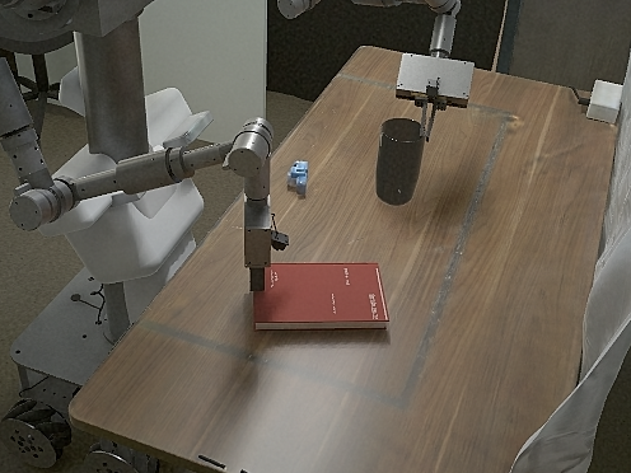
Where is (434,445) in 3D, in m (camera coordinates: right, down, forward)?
(0.183, 0.323, 1.302)

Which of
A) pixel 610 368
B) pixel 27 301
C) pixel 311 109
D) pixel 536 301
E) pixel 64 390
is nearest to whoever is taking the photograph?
pixel 610 368

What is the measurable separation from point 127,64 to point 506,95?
1.01 m

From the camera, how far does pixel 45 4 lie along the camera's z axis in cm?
144.9

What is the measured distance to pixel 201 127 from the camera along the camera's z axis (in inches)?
81.26

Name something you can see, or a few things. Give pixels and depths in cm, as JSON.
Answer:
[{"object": "dark grey container", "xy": [398, 154], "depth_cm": 168.8}, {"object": "red book", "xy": [356, 295], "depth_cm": 150.9}, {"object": "white power socket box", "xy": [604, 112], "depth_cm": 210.6}]

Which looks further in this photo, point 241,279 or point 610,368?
point 241,279

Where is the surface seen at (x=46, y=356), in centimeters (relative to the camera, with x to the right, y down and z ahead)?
(-70.1, 31.3, 218.4)

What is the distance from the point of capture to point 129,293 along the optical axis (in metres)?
2.11

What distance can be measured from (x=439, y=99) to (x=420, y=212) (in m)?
0.24

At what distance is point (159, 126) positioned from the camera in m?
2.04

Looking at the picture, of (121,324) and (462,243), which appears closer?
(462,243)

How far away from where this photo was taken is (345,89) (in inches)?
86.47

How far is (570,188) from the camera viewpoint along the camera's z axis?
1.88 metres

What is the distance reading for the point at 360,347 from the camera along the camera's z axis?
4.786 feet

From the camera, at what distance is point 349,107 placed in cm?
212.2

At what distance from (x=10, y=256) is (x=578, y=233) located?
2005 mm

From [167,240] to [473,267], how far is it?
765mm
